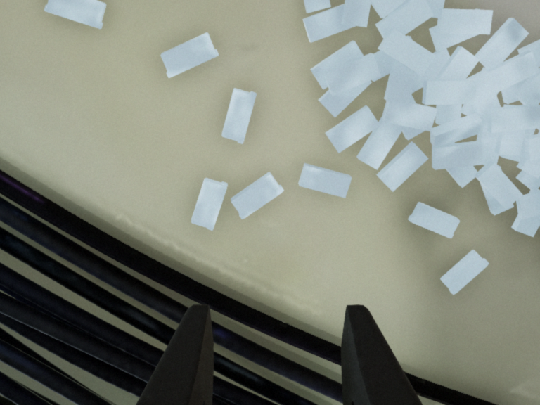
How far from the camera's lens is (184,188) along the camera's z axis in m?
0.184

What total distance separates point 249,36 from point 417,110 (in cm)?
4.9

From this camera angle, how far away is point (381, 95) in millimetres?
180

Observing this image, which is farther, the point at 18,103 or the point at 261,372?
the point at 261,372

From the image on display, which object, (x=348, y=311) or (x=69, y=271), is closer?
(x=348, y=311)

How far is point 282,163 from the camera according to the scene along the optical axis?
0.184 metres

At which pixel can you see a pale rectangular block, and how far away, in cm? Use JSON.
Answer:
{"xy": [502, 37], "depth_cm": 17.3}

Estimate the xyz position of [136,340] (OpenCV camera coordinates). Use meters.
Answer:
(-0.039, 0.040, 0.189)

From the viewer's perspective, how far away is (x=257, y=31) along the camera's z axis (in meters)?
0.172

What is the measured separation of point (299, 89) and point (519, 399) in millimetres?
128

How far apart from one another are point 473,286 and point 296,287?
55 mm

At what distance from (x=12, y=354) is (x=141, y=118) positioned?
3.00 inches

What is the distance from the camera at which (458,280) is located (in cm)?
19.5

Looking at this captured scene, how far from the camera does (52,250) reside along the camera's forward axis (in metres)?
0.180

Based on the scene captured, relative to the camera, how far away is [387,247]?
19.4 centimetres

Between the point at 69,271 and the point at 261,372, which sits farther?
the point at 261,372

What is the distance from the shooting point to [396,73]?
17.1cm

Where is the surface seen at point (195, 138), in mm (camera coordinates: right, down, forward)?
(-21, -18, 179)
